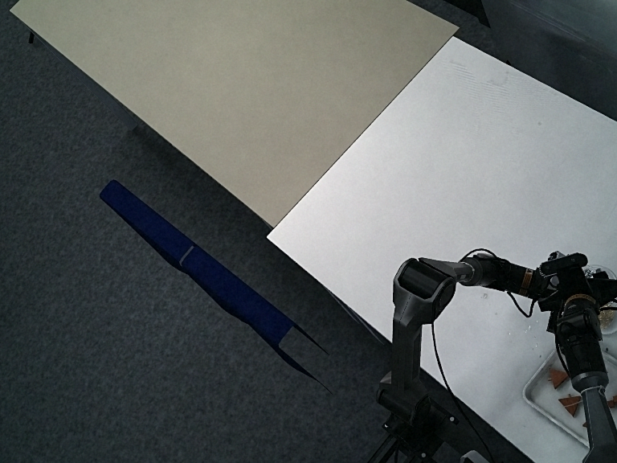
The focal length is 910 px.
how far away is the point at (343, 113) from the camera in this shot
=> 238 centimeters
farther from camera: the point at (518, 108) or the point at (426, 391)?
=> the point at (518, 108)
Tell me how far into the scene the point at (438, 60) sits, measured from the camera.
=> 234 centimeters
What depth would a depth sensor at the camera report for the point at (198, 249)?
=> 217 centimeters
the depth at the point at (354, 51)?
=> 246 centimeters
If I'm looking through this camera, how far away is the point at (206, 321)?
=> 315 centimeters
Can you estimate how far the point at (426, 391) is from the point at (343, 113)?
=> 89 centimeters
